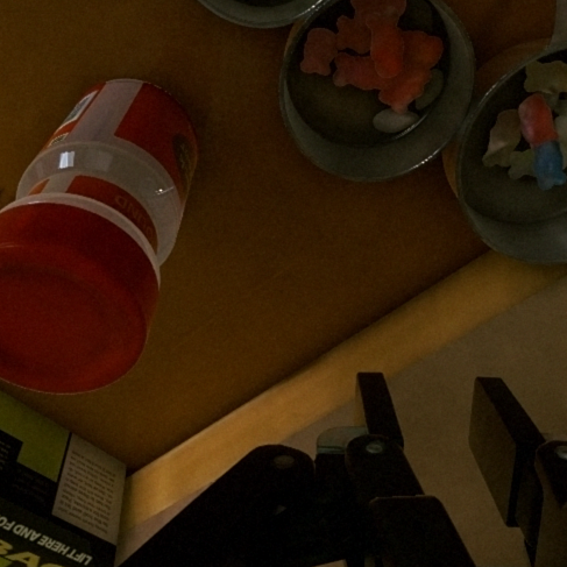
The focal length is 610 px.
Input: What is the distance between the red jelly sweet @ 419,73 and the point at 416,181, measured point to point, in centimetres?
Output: It's about 5.3 cm.
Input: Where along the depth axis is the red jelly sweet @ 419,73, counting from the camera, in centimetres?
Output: That's 24.0 cm.
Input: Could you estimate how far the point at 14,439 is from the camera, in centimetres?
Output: Approximately 34.1 cm.
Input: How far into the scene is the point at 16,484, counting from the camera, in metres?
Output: 0.326 m or so.
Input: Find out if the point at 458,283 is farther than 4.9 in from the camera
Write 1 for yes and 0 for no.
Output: 1
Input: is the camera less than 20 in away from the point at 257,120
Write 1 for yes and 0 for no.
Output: 1
